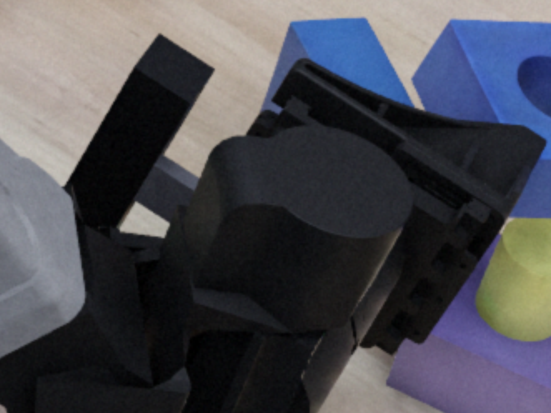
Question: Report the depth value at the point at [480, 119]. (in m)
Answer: approx. 1.66 m

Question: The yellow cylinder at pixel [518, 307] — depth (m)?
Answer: approx. 1.73 m

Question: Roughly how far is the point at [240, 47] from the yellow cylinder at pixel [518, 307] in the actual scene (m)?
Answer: approx. 0.23 m

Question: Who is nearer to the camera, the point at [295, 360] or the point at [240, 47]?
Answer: the point at [295, 360]

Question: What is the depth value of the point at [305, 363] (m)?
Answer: approx. 1.48 m

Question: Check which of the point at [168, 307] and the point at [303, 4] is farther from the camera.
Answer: the point at [303, 4]

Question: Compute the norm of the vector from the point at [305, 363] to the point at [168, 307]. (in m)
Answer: approx. 0.05 m

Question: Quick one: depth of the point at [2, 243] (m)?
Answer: approx. 1.43 m

